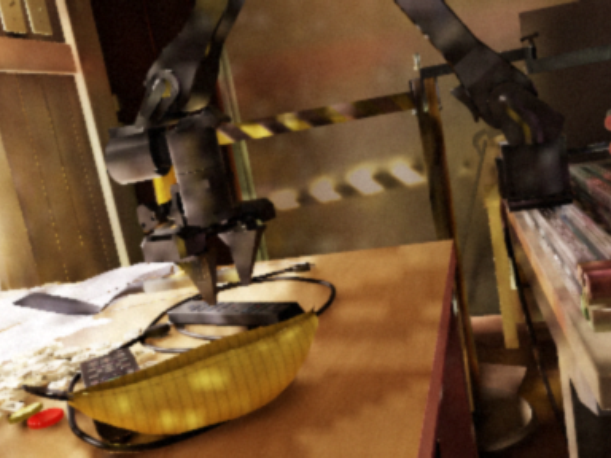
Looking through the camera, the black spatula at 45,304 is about 0.9m away.
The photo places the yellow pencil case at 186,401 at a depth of 0.5m.
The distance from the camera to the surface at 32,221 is 1.4m.
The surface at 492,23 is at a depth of 2.3m.
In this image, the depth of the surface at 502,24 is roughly 2.3m.
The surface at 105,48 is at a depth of 1.8m.
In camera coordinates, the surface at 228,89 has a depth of 2.6m.
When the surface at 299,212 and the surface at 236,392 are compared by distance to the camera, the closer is the surface at 236,392.
